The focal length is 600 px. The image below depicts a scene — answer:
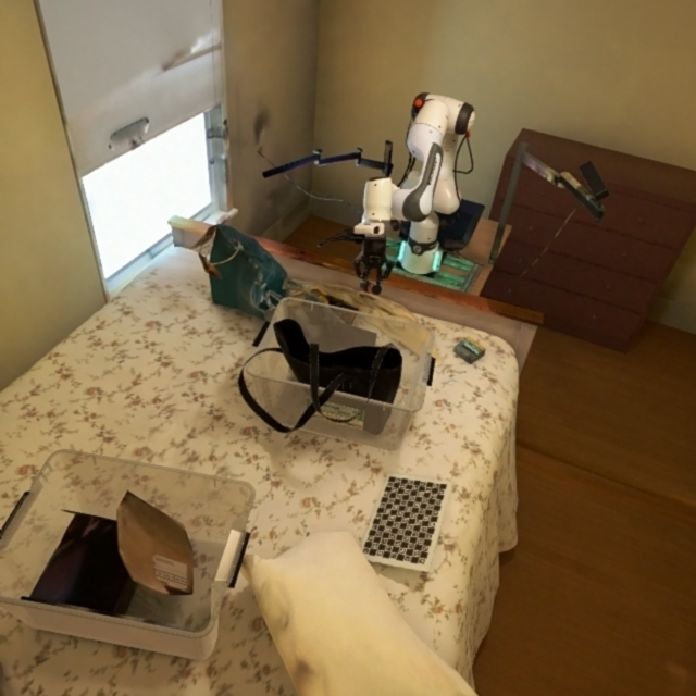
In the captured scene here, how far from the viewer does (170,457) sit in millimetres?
1852

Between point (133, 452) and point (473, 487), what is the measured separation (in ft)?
3.463

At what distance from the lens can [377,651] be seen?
1.272 metres

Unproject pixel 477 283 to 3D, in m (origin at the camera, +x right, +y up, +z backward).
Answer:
(0.552, 0.275, -2.545)

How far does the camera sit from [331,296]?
2.408 meters

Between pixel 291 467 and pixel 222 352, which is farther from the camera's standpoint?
pixel 222 352

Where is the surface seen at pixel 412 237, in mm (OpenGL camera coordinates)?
(259, 442, -2402)

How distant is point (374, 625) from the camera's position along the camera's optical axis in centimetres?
132.1

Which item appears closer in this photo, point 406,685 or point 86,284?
point 406,685

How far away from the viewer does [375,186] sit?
71.93 inches

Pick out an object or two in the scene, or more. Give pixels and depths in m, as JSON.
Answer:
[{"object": "teal bag", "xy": [241, 259], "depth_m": 2.188}, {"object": "brown cardboard package", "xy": [154, 547], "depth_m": 1.482}, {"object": "small box", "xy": [462, 348], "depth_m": 2.246}, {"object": "checkerboard calibration board", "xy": [405, 529], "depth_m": 1.682}, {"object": "black bag", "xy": [378, 381], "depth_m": 1.795}]

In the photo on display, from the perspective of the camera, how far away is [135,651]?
1434 millimetres

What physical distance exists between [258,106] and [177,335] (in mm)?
1663

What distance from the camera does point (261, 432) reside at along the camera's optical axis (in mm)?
1948

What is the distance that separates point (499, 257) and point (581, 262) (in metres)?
0.451

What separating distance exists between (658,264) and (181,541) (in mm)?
2769

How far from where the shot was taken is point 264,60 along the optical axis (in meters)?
3.201
